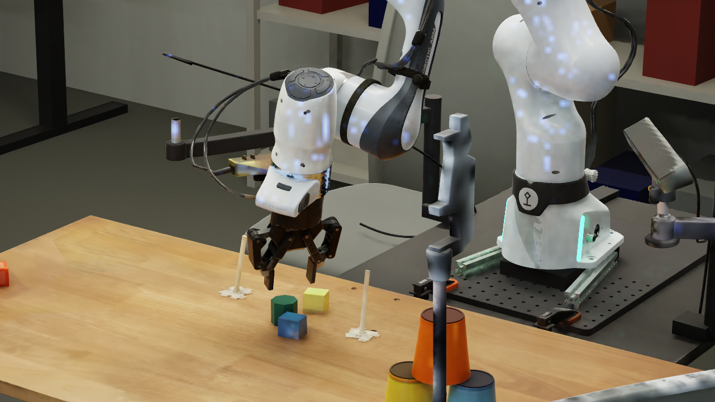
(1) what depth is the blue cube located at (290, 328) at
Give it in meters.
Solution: Roughly 2.82 m from the viewpoint.
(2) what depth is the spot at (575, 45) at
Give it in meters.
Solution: Roughly 2.90 m from the viewpoint.
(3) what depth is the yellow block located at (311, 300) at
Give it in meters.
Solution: Roughly 2.92 m from the viewpoint.
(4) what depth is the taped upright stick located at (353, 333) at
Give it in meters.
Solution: Roughly 2.84 m from the viewpoint.
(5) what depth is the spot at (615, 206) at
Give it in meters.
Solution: Roughly 3.48 m from the viewpoint.
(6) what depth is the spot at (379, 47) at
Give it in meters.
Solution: Roughly 4.15 m from the viewpoint.
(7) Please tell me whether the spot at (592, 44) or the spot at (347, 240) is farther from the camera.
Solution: The farther one is the spot at (347, 240).
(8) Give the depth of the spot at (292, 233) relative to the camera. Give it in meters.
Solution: Close to 2.79 m.
